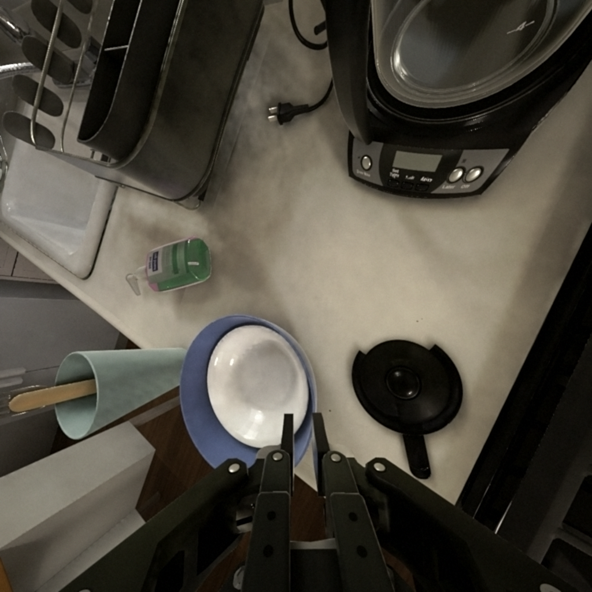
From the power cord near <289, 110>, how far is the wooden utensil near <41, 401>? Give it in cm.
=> 45.6 cm
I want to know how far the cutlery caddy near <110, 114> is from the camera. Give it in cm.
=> 17.5 cm
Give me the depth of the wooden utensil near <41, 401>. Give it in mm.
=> 215 mm
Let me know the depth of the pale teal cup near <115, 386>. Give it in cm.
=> 21.1 cm
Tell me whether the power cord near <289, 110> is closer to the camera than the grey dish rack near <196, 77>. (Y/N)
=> N
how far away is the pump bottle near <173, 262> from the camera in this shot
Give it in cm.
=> 29.2 cm
